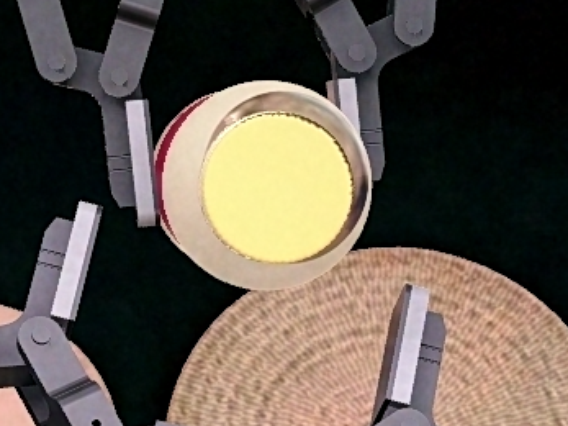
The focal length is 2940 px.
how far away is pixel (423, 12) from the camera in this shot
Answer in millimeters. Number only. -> 875
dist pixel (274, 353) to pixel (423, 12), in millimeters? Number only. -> 200
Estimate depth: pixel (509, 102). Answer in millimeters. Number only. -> 1100
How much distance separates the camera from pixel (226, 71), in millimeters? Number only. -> 1105
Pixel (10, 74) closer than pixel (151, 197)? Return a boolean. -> false
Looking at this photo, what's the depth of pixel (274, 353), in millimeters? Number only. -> 1037
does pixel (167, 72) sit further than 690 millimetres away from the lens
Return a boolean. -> true
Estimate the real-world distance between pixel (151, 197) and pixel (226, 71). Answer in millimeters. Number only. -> 239
